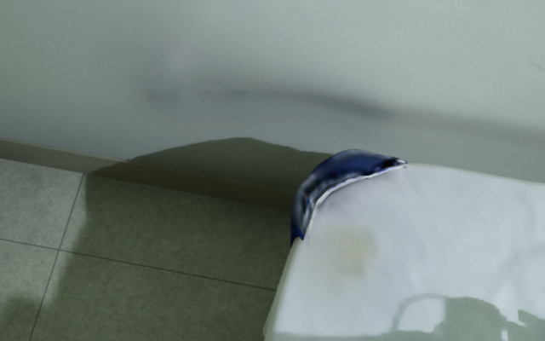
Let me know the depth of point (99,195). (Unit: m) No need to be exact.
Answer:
about 3.0 m
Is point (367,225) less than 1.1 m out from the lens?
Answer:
no
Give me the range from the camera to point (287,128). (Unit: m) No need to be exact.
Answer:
about 2.7 m
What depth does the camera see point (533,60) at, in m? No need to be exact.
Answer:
about 2.3 m
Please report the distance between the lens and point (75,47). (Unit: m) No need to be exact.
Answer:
about 2.6 m
